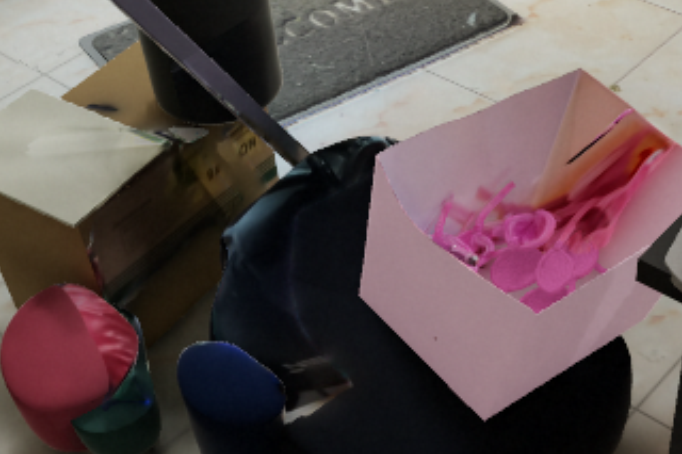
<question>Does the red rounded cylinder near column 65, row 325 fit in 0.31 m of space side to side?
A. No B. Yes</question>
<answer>B</answer>
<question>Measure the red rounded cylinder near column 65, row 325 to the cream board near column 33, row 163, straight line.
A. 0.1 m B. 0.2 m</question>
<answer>B</answer>
